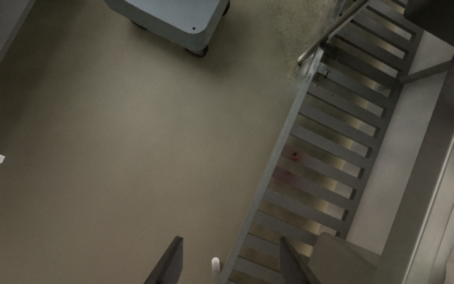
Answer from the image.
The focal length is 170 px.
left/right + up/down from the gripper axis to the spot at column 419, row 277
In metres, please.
It's 0.240 metres to the right and 0.066 metres down in the gripper's frame.
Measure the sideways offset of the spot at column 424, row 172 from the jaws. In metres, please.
Probably 0.276 metres to the right.
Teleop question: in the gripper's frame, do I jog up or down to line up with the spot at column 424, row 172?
To aim directly at the spot at column 424, row 172, the end effector must shift, in its own frame, up.
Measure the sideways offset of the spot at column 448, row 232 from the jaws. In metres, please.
Probably 0.297 metres to the right.
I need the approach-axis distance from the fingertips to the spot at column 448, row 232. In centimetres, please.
Around 7.4 centimetres forward.
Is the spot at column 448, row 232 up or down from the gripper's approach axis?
In gripper coordinates, the vertical direction toward the spot at column 448, row 232 is down.
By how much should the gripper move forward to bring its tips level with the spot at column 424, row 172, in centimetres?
Approximately 8.1 centimetres.
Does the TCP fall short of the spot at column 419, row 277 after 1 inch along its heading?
Yes.
